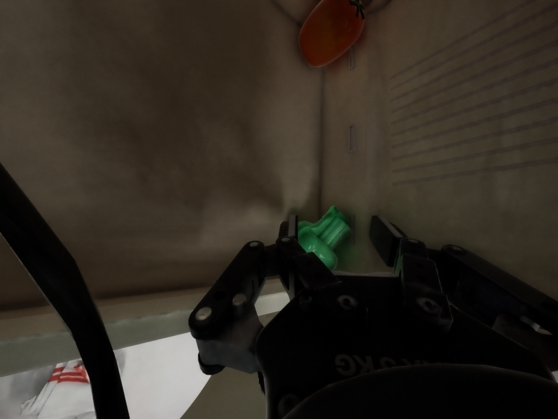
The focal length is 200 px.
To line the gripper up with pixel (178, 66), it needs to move 11.7 centimetres to the left.
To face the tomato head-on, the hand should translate 0.2 centimetres to the left and 15.9 centimetres up.
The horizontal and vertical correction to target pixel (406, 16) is 6.4 centimetres to the right and 16.8 centimetres up.
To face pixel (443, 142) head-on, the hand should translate 7.6 centimetres to the right and 6.5 centimetres up.
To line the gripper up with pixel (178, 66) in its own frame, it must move 11.6 centimetres up.
